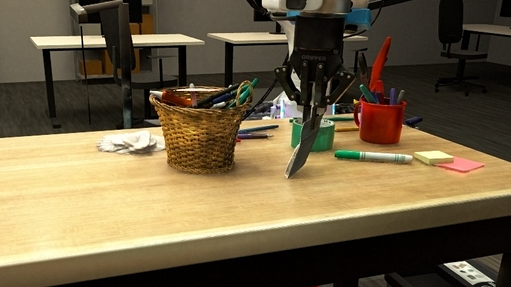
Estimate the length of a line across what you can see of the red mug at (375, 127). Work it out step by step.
Actual size ≈ 7.9 cm
Edges: (373, 143), (380, 105)
Apparent size = √((380 - 373)² + (143 - 105)²) = 39 px
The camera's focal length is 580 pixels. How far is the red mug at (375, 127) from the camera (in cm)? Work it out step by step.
Depth = focal length · actual size / apparent size = 580 · 7.9 / 39 = 117.5 cm
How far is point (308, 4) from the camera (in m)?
0.834
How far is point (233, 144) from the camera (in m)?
0.996
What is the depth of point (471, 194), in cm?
90.1
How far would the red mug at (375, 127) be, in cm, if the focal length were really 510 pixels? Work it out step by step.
Depth = focal length · actual size / apparent size = 510 · 7.9 / 39 = 103.3 cm
